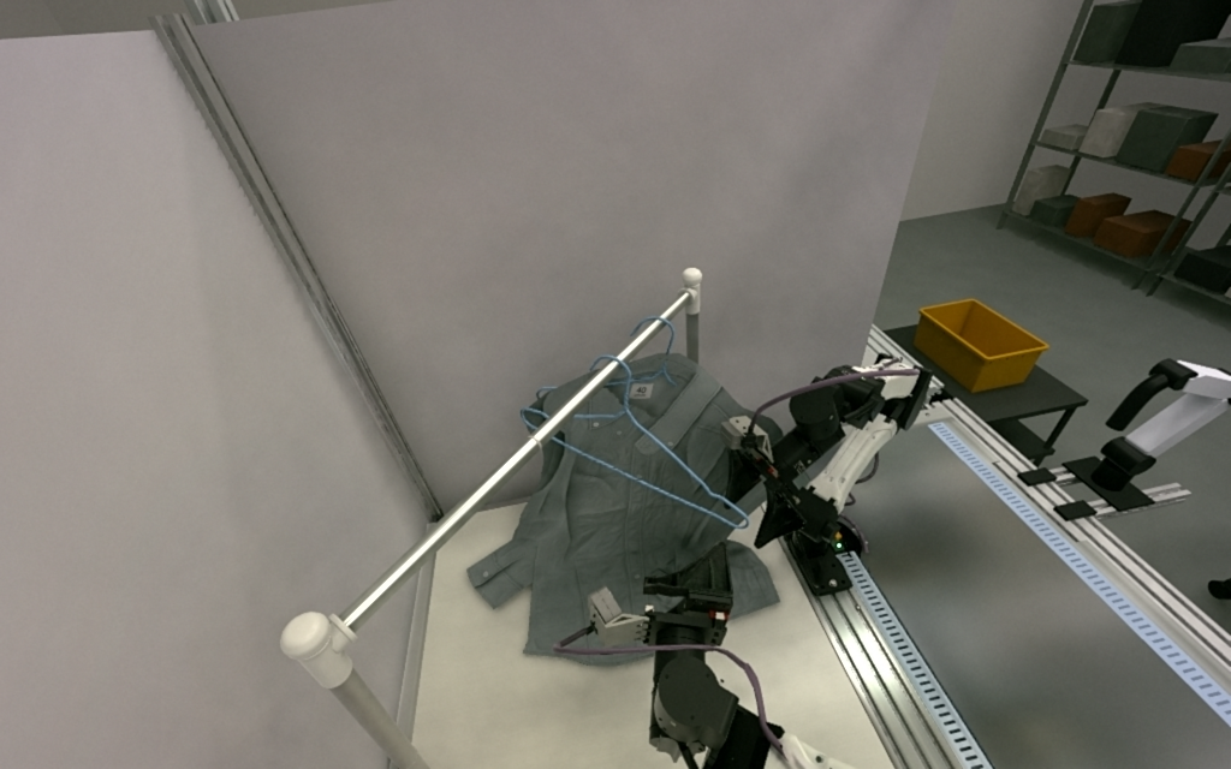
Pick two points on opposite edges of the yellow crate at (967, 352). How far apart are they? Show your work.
Real span ≈ 31.6 cm
Edge pixels: (953, 378), (995, 311)
Span in the image = √((995 − 953)² + (378 − 311)²) = 79 px
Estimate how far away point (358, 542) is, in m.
0.814
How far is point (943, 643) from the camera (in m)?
0.816
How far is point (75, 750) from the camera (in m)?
0.355
